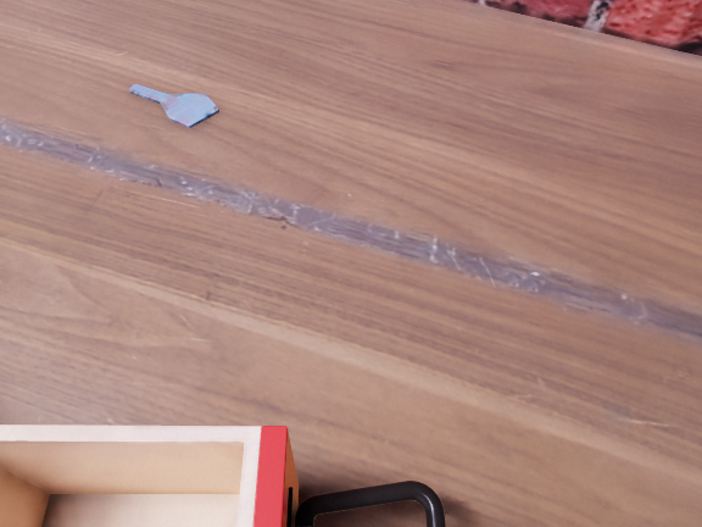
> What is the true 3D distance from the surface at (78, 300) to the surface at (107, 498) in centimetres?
11.5
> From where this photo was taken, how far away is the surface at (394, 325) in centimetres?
33.5
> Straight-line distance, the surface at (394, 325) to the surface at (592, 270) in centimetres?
12.9
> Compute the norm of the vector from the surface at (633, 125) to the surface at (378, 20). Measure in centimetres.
21.6
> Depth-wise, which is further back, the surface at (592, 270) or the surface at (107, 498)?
surface at (592, 270)
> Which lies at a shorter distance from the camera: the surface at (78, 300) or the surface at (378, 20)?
surface at (78, 300)
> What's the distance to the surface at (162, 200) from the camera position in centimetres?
37.9
